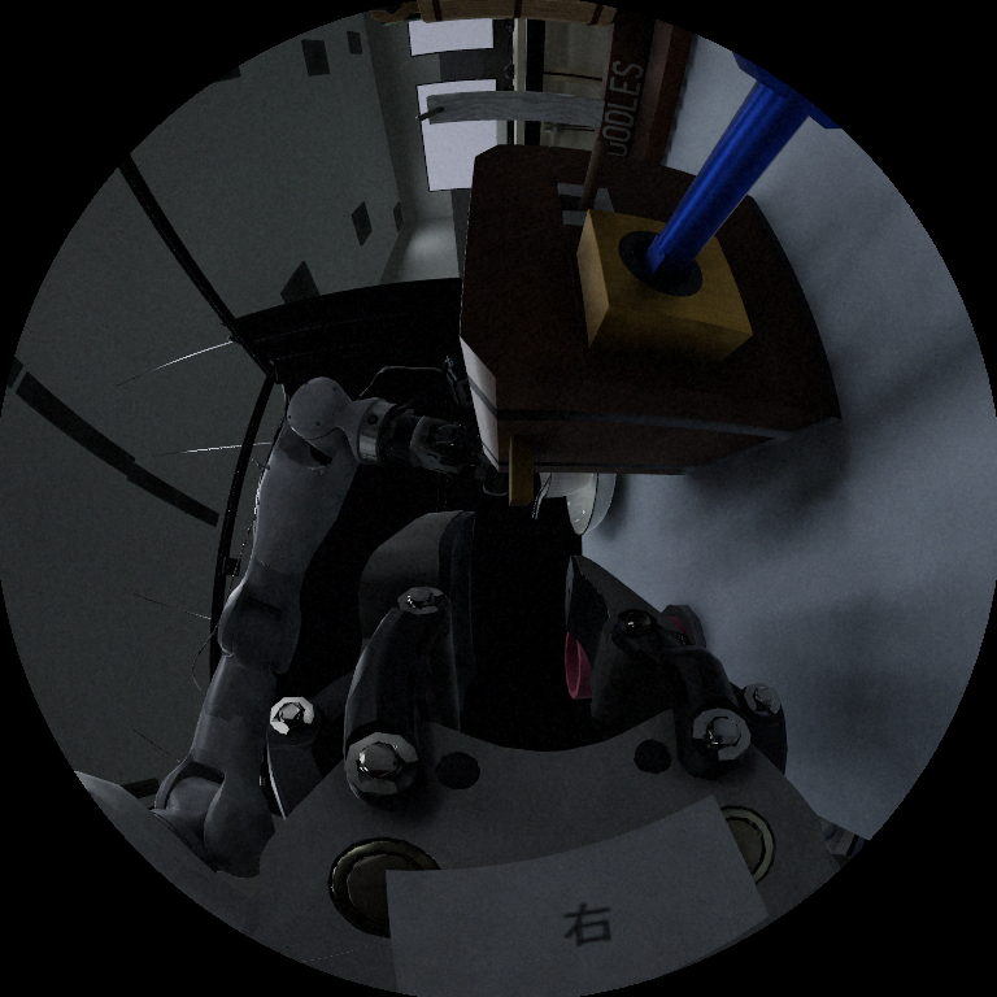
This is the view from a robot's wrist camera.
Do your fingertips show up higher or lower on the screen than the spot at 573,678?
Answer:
Higher.
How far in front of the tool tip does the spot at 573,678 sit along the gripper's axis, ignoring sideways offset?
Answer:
Approximately 47 millimeters.
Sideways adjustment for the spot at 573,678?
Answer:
Right by 41 millimeters.
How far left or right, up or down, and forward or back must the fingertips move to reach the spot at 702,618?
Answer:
Right by 114 millimeters, then down by 65 millimeters, then forward by 36 millimeters.
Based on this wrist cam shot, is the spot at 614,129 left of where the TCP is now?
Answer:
No.
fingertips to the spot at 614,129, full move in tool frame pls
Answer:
Right by 82 millimeters, then up by 279 millimeters, then forward by 136 millimeters.
